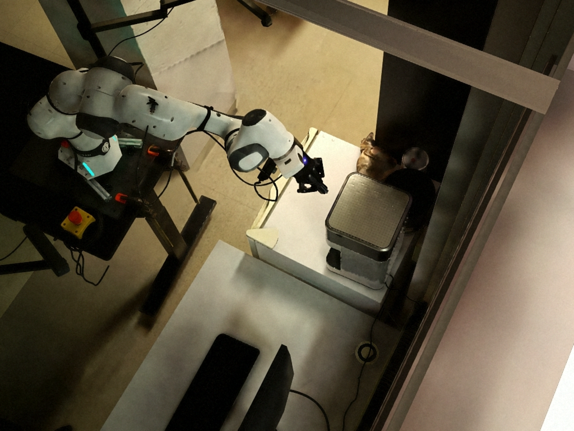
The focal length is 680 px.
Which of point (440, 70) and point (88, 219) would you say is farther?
point (88, 219)

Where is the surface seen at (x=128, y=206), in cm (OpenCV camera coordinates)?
(-54.2, -3.0, 233.2)

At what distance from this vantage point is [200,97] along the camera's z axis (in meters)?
3.14

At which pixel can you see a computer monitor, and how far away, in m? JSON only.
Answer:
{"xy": [256, 417], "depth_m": 1.726}

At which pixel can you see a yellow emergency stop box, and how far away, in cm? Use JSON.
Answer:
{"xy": [78, 222], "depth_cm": 221.9}

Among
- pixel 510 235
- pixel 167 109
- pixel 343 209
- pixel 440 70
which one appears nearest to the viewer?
pixel 440 70

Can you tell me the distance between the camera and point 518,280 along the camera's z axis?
0.85 metres

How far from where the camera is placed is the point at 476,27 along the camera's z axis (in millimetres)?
1655

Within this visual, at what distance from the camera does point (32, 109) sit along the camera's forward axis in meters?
2.00

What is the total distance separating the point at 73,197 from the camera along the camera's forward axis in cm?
234.7

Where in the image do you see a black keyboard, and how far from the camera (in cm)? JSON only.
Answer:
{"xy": [197, 415], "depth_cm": 219.2}

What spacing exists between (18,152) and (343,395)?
142.2 cm

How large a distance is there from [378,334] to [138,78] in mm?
1386

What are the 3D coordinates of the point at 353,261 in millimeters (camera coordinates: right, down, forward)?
(199, 137, 2053)

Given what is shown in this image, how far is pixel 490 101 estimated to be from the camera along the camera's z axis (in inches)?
46.13

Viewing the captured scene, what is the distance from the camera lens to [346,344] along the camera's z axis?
227.5 centimetres

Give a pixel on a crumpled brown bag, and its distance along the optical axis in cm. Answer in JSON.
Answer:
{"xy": [377, 167], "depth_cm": 231.8}

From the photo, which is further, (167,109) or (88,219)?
(88,219)

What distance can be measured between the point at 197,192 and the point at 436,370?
260.3 cm

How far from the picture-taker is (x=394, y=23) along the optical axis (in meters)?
0.44

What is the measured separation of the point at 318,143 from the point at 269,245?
425 millimetres
